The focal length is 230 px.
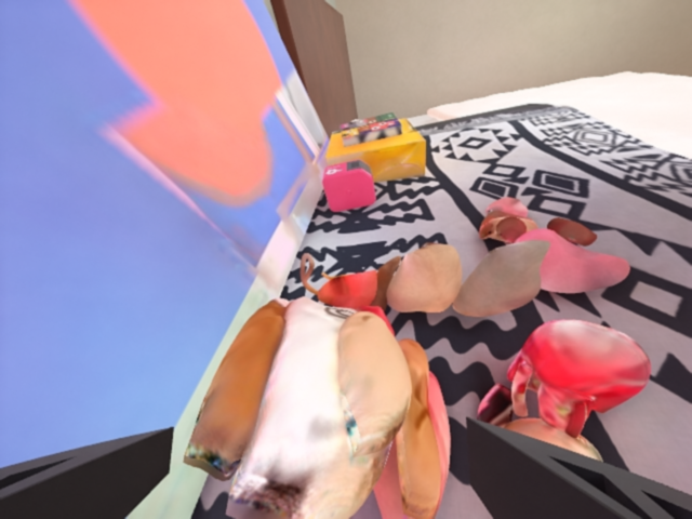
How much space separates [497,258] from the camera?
145 millimetres

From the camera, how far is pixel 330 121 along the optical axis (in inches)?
41.61

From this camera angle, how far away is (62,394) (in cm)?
10.5

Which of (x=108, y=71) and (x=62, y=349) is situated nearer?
(x=62, y=349)

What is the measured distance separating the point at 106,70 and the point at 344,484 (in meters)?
0.275

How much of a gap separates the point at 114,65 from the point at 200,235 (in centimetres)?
12.9

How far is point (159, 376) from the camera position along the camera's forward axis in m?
0.140

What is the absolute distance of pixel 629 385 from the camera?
0.373 feet

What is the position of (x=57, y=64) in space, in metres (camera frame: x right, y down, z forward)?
(-0.171, -0.116, 0.133)

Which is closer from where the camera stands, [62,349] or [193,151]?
[62,349]

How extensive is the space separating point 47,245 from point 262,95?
12.69 inches

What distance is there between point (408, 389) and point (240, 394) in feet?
0.202

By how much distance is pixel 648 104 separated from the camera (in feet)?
3.324

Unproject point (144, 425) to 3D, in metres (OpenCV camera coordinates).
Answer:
(-0.115, 0.094, 0.128)

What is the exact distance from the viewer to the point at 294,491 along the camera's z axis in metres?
0.070

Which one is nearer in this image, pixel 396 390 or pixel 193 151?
pixel 396 390

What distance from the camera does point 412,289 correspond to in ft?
0.564
